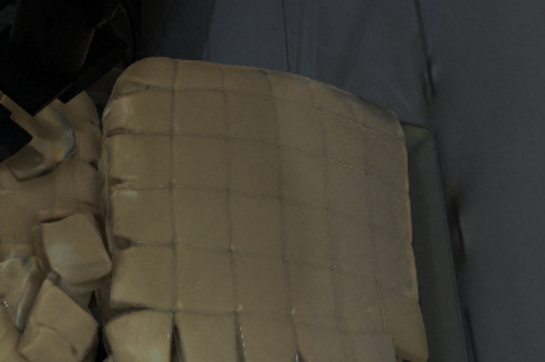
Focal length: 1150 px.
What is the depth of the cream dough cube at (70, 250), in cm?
85.1
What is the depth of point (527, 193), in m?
0.89
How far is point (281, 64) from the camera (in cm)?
153.9
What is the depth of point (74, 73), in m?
0.83
